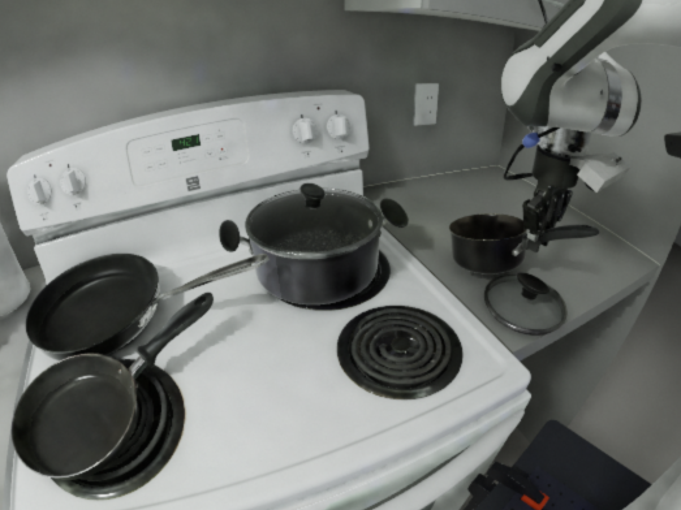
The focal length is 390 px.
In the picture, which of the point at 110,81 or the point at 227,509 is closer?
the point at 227,509

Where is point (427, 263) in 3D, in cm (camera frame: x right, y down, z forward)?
(16.8, 1.6, 73.7)

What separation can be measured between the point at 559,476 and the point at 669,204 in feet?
2.117

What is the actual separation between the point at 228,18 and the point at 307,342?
25.67 inches

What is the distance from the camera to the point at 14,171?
1.792 ft

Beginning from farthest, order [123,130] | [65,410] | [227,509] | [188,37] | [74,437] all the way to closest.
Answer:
1. [188,37]
2. [123,130]
3. [65,410]
4. [74,437]
5. [227,509]

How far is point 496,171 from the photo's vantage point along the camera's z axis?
1.153m

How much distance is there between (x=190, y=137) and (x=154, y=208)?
0.541ft

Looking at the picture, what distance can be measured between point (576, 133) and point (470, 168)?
0.712 meters

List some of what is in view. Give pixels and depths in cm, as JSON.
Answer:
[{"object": "pot", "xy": [340, 271], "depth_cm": 59.1}, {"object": "small black frying pan", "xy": [76, 422], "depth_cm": 41.6}, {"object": "glass lid", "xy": [327, 232], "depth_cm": 58.3}, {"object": "black saucepan", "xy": [496, 250], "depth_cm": 63.1}]

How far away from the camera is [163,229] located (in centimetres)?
74.0

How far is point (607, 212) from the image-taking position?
845 mm

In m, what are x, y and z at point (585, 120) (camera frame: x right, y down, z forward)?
(0.280, -0.157, 0.369)

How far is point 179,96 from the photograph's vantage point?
72.5cm

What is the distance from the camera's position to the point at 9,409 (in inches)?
16.68

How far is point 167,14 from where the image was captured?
2.044ft

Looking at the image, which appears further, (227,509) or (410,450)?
(410,450)

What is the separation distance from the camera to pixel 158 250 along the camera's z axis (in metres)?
0.751
